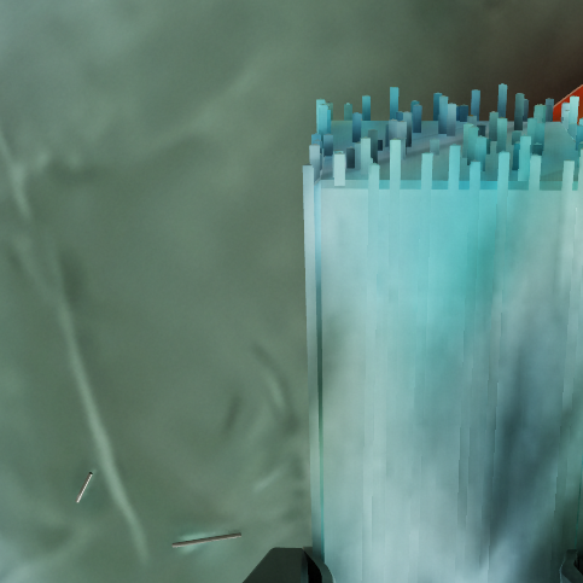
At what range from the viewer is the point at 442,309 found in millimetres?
89

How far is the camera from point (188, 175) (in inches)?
7.38

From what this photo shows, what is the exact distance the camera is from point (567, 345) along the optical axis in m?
0.09

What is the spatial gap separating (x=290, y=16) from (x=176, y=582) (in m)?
0.12

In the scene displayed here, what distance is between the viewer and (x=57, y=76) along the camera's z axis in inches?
7.25

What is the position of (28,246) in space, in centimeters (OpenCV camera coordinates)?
(-4.9, -0.8, 19.5)

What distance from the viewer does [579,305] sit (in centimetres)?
8.8

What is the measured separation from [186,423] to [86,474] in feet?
0.08

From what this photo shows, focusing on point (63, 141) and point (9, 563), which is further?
point (9, 563)

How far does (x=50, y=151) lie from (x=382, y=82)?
0.06 metres

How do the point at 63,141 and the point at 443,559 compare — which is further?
the point at 63,141

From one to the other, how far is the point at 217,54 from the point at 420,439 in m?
0.10

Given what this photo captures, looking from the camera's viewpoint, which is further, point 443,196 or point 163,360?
point 163,360

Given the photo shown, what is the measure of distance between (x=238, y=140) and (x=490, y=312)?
103 millimetres

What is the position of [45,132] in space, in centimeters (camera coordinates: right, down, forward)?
(-4.4, -2.9, 18.7)

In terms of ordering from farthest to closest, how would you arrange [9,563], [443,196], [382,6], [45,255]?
[9,563] > [45,255] > [382,6] > [443,196]

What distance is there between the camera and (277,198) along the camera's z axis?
0.19 meters

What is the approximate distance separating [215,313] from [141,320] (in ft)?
0.05

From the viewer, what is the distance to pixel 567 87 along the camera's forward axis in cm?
17.5

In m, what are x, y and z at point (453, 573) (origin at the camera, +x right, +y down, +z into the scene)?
(0.015, 0.027, 0.099)

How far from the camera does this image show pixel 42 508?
21.2 centimetres

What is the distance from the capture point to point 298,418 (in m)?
0.20

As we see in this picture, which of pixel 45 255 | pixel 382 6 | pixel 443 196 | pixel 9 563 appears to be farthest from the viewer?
pixel 9 563
